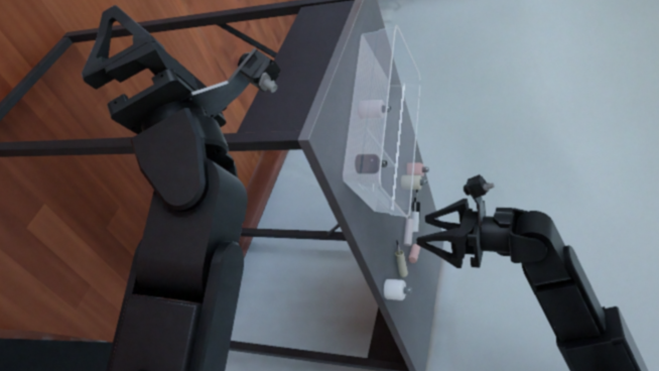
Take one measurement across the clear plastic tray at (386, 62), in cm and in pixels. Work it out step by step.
Physical size ≈ 30.3 cm
Opposite edges: (375, 211), (389, 28)
Size in the image = √((389 - 375)² + (211 - 28)²) = 184 px
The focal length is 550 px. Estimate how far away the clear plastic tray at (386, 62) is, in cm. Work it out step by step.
Distance from the camera = focal length · physical size / size in the image = 550 · 30.3 / 184 = 90.6 cm
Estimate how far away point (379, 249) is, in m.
0.975
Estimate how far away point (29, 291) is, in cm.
115.0
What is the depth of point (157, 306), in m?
0.410
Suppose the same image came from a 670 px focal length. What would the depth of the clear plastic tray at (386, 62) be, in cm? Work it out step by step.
Distance from the camera = focal length · physical size / size in the image = 670 · 30.3 / 184 = 110.3 cm
